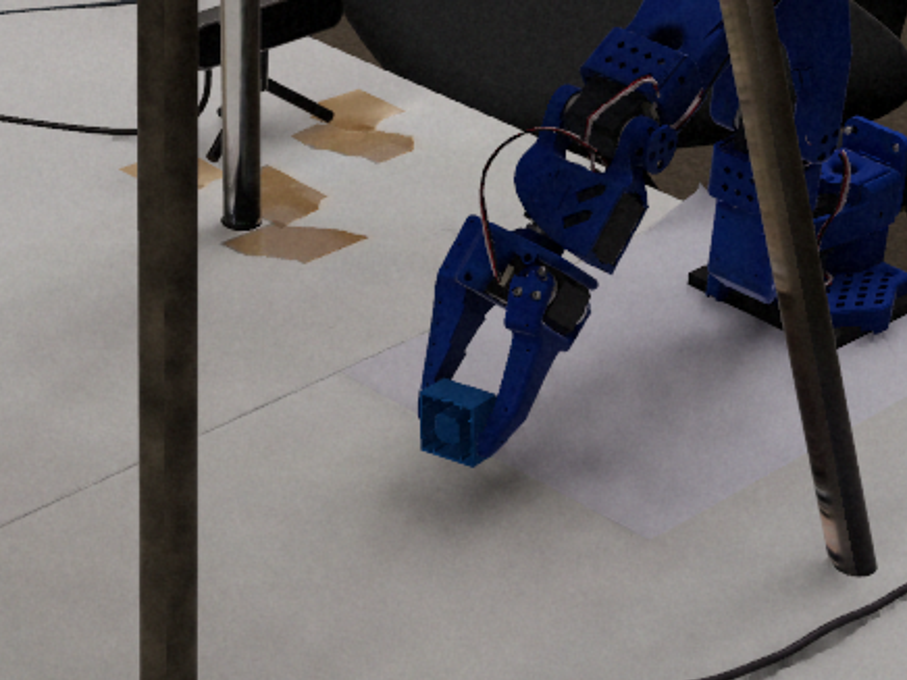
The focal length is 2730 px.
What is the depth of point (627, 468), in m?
1.359
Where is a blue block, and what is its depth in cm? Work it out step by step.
Pixel: (456, 429)
Opposite edges: (449, 459), (460, 382)
Apparent size = sqrt((460 - 449)^2 + (459 - 382)^2) = 78 px
Real size ≈ 3.7 cm
Distance from the camera = focal length * real size / apparent size = 2730 * 3.7 / 78 = 129.5 cm
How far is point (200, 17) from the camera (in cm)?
161.7
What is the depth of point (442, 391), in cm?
130.9
